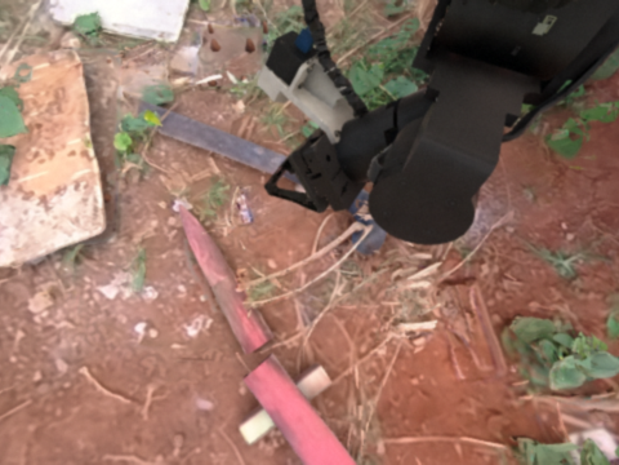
the spot at pixel (x=303, y=421) vs the weed seen at (x=528, y=328) closest	The spot at pixel (x=303, y=421).
the brick seen at (x=253, y=424) depth from viewpoint	323 mm.
larger camera distance the spot at pixel (x=297, y=384) or the orange stained board seen at (x=38, y=187)	The orange stained board seen at (x=38, y=187).
the long pinkish-red strip seen at (x=302, y=420) depth estimate	315 mm.
closest to lens, the spot at pixel (x=502, y=417) or the spot at pixel (x=294, y=140)	The spot at pixel (x=502, y=417).
